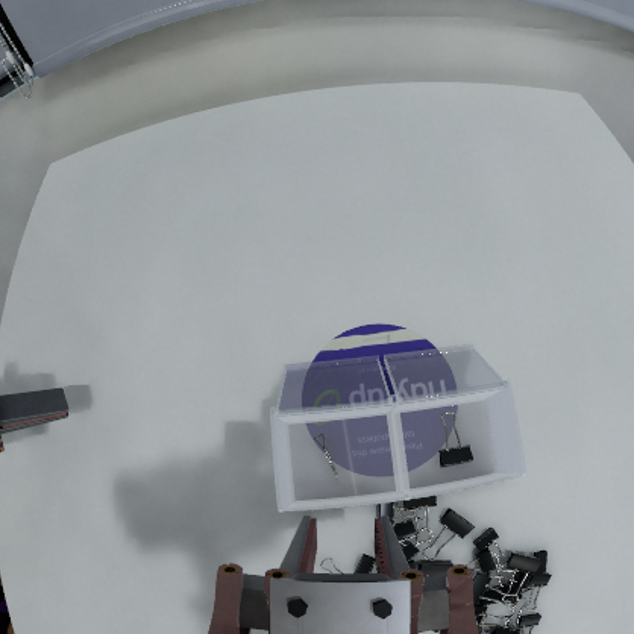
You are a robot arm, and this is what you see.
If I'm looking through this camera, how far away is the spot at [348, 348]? Around 30.5 centimeters.
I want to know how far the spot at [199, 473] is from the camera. Around 27.6 centimeters.
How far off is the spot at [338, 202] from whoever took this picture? Around 36.4 centimeters.
